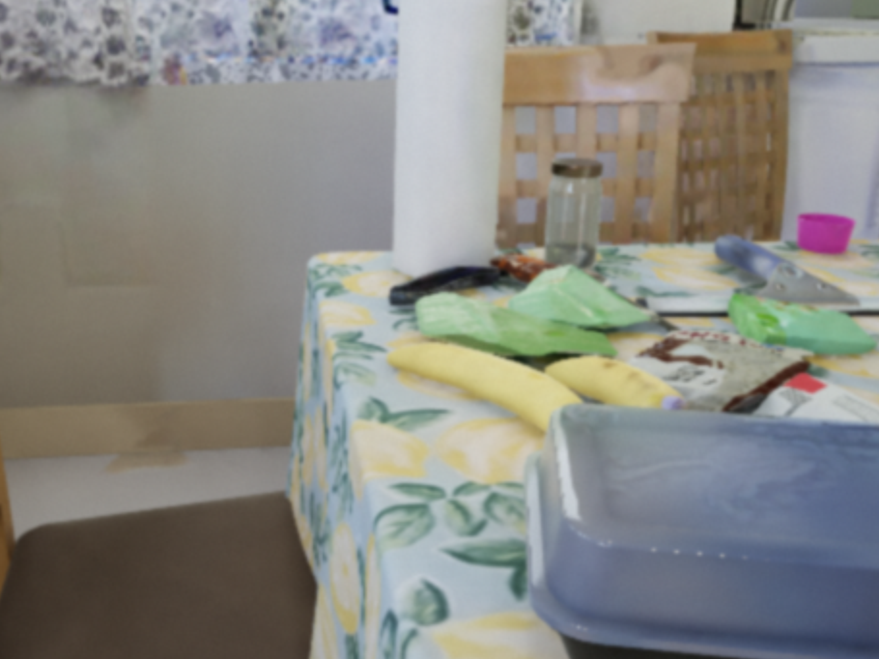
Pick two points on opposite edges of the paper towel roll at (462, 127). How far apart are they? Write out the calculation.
True size: about 9.8 cm
Opposite edges: (396, 126), (500, 128)
Size in the image = sqrt((500 - 396)^2 + (128 - 126)^2) = 104 px
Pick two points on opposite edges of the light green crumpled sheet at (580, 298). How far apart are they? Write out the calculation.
True size: about 10.7 cm
Opposite edges: (529, 284), (650, 318)
Size in the image = sqrt((650 - 529)^2 + (318 - 284)^2) = 126 px
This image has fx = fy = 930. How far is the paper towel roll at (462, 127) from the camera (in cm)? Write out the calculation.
Depth = focal length * true size / size in the image = 930 * 9.8 / 104 = 87.6 cm
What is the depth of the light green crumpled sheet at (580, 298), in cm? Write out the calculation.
Depth = focal length * true size / size in the image = 930 * 10.7 / 126 = 79.0 cm
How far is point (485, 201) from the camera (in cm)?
88.5
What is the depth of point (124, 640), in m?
0.83
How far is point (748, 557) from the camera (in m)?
0.34
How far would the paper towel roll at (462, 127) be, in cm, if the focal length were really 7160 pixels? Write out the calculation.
Depth = focal length * true size / size in the image = 7160 * 9.8 / 104 = 674.7 cm
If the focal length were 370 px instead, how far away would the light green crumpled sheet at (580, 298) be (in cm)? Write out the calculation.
Depth = focal length * true size / size in the image = 370 * 10.7 / 126 = 31.4 cm
